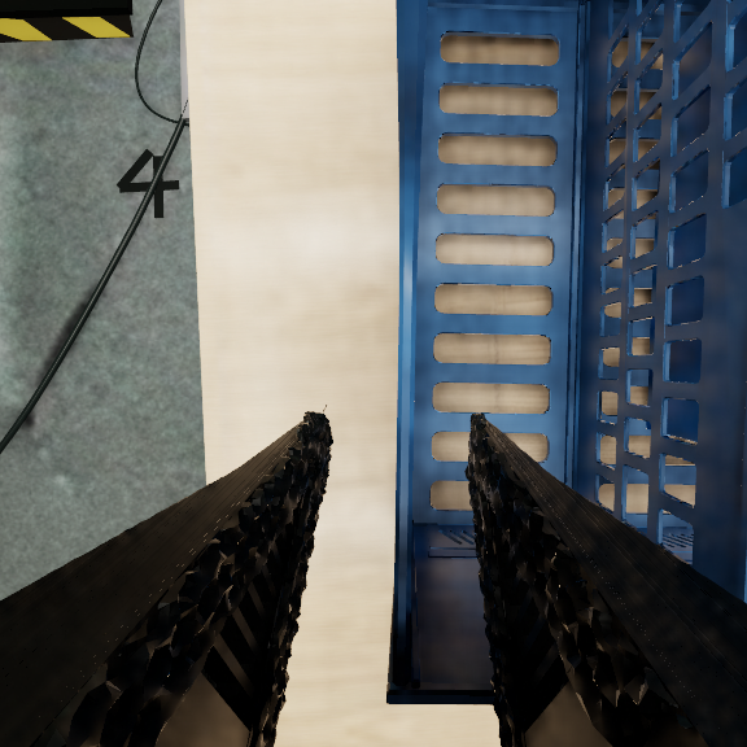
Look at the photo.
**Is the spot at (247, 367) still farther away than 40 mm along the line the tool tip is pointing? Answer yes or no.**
Yes.

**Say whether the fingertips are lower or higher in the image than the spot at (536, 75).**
Lower.

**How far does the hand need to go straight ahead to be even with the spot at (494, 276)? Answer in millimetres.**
89 mm.

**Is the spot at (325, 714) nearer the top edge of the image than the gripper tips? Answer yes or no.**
No.

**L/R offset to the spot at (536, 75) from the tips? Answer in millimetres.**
Right by 63 mm.

